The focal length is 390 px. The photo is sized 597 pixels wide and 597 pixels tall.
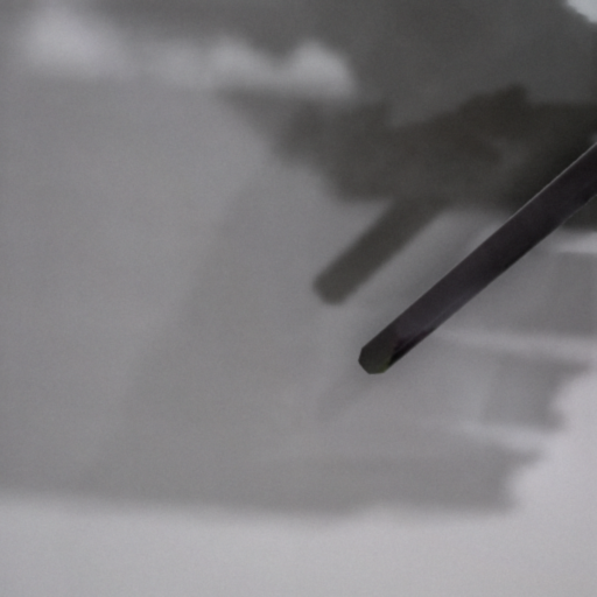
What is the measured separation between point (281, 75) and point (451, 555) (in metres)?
0.17

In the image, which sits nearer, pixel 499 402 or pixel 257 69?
pixel 257 69

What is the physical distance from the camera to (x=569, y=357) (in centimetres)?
12.3

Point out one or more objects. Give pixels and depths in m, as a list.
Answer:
- black pencil [557, 203]: 0.086 m

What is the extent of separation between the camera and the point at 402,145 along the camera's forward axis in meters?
0.11

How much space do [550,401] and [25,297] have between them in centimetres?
17.1

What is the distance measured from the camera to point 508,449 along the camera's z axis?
133 millimetres

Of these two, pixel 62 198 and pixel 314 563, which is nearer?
pixel 62 198

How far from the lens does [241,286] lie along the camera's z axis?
4.68 inches

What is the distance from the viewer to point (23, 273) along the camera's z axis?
120 mm

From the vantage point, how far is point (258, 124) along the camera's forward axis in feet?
0.35

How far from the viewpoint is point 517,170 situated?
10.7cm

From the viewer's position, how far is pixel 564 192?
8.6 centimetres

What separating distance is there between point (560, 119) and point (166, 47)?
0.10 m

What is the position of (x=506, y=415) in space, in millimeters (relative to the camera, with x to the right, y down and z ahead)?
(69, 39, 129)

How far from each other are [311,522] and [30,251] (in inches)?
5.21

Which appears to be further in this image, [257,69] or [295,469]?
[295,469]

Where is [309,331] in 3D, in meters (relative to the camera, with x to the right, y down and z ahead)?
(0.003, 0.010, 0.123)
